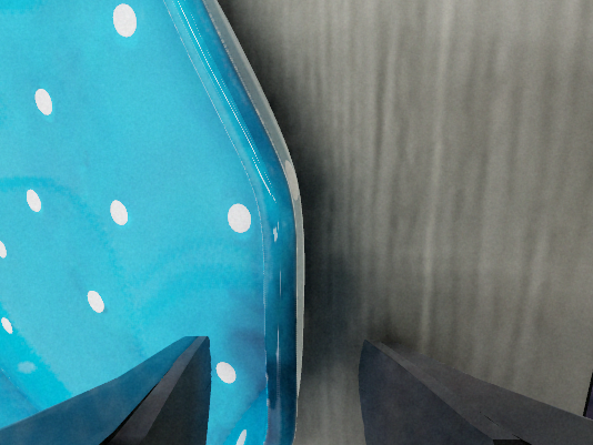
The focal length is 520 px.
Please report the distance between the lens and the point at (x=288, y=22). Answer in a sentence. -> From the viewpoint of this photo, the point at (x=288, y=22) is 3.9 inches away.
Depth reading at the point at (x=218, y=283)? Answer in a sentence. -> The distance from the camera to the point at (x=218, y=283) is 4.8 inches.
The point at (x=164, y=221) and the point at (x=465, y=305): which is further from the camera? Answer in a sentence. -> Given the point at (x=164, y=221) and the point at (x=465, y=305), the farther one from the lens is the point at (x=164, y=221).
